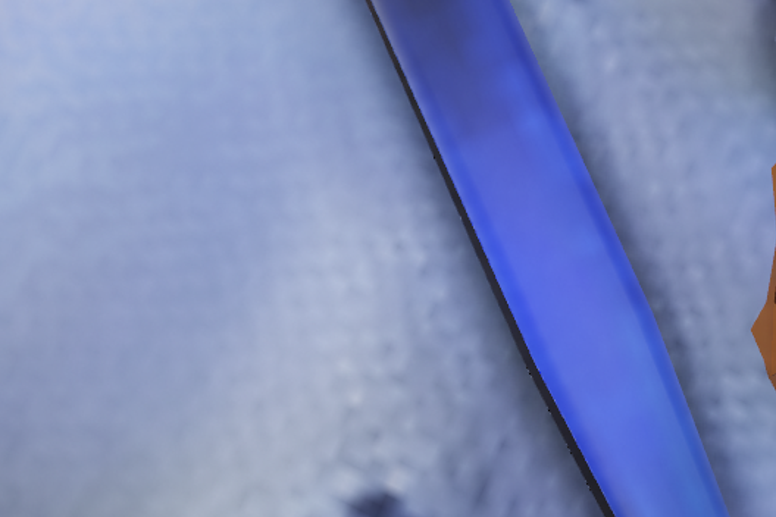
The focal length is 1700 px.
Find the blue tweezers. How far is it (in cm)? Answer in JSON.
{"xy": [496, 147], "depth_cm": 12.5}
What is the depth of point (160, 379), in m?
0.129
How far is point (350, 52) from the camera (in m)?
0.133
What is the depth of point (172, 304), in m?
0.130
